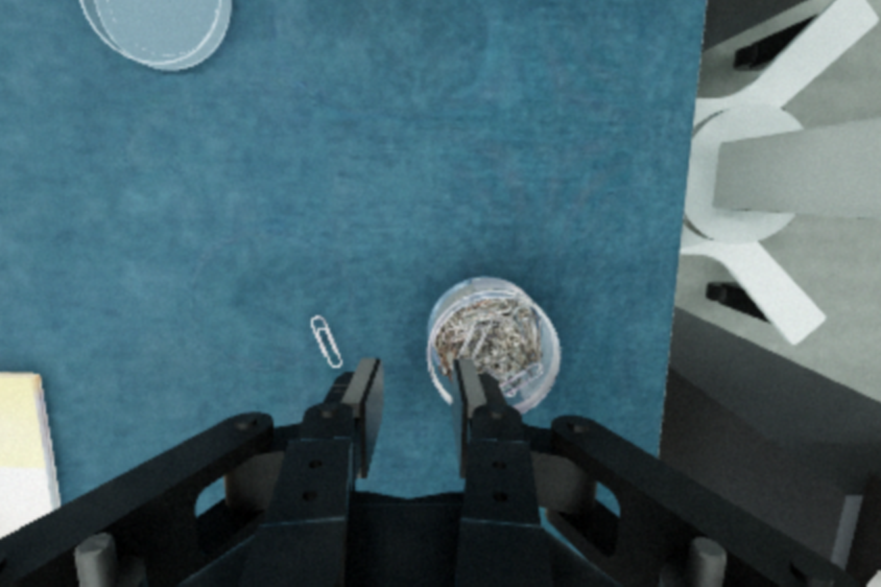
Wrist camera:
To touch the point at (32, 32), the robot must shift its gripper 171 millimeters to the left, 134 millimeters up and 82 millimeters forward.
